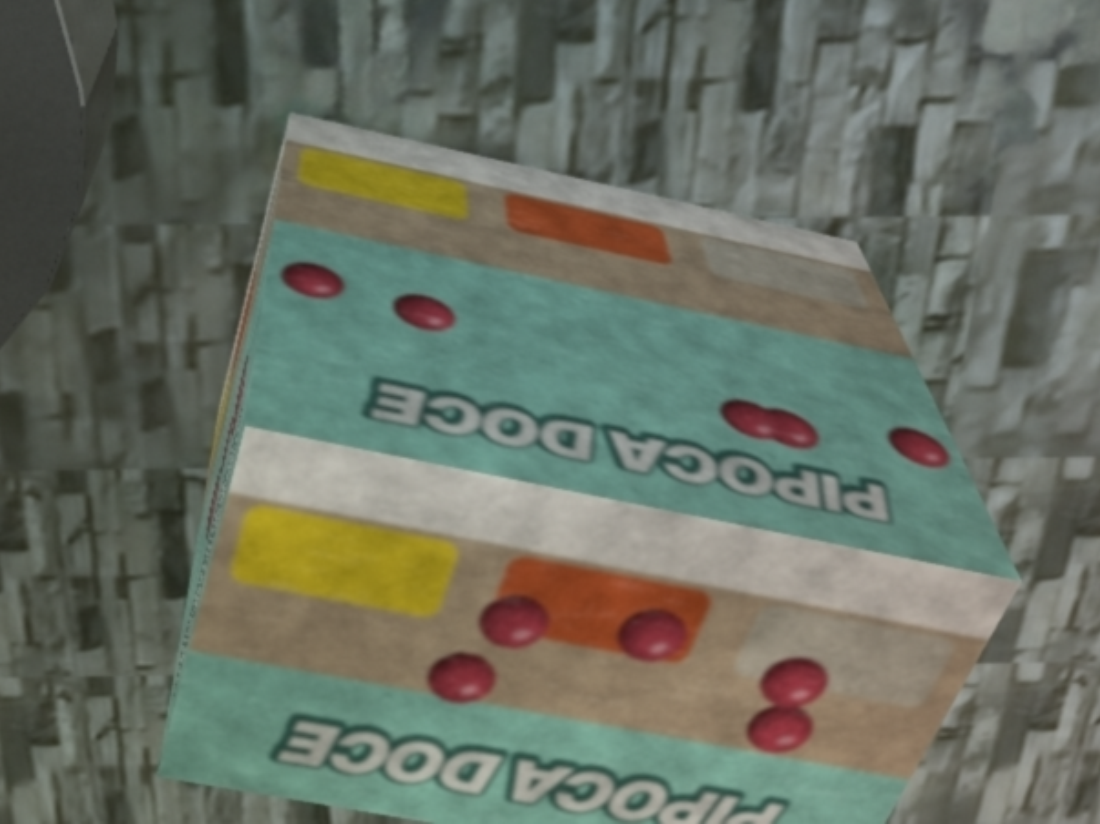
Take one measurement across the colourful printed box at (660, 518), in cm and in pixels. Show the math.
Physical size ≈ 56.6 cm
Endpoints: (213, 443), (1021, 580)
Apparent size = √((1021 - 213)² + (580 - 443)²) = 820 px
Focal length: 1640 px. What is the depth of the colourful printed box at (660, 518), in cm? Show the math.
Distance = focal length · physical size / apparent size = 1640 · 56.6 / 820 = 113.2 cm
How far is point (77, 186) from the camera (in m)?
1.14
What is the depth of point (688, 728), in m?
1.21
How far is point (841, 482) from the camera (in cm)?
119.5
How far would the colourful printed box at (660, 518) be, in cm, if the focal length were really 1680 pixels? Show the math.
Distance = focal length · physical size / apparent size = 1680 · 56.6 / 820 = 116.0 cm
